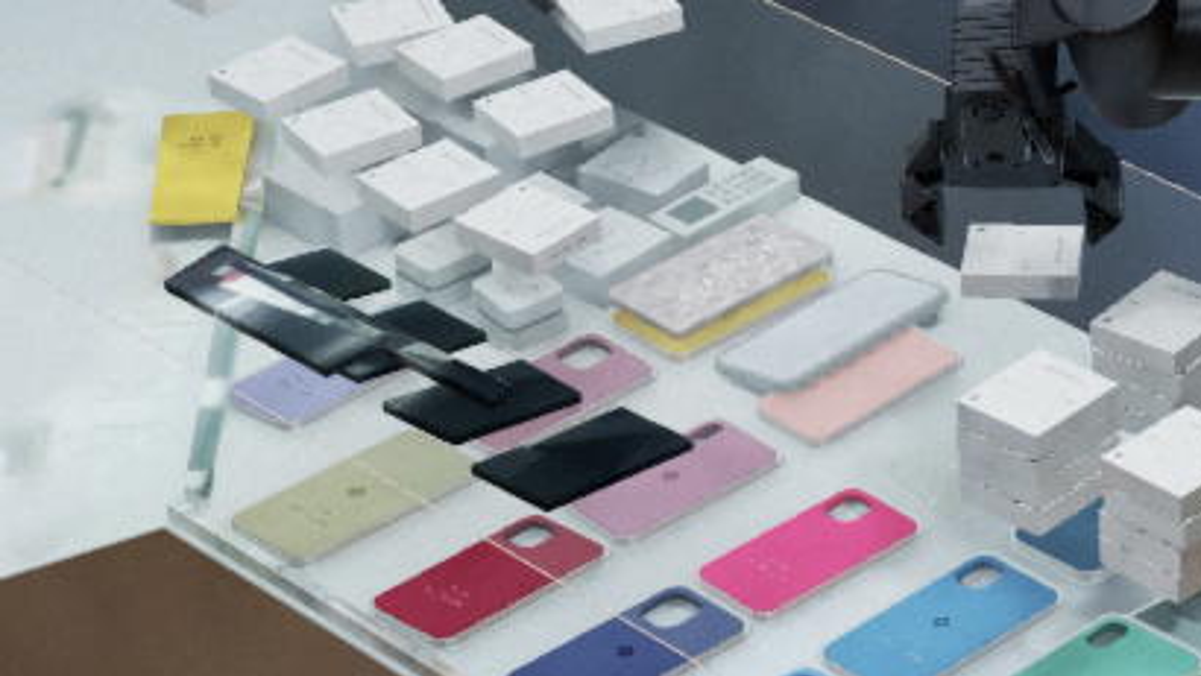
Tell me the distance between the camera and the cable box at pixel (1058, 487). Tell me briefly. About 2.96 m.
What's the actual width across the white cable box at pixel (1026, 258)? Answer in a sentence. That'd be about 0.08 m.
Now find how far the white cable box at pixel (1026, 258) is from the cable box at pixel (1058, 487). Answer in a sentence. It's about 0.30 m.
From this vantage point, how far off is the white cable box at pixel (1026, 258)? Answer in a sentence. Its depth is about 3.22 m.
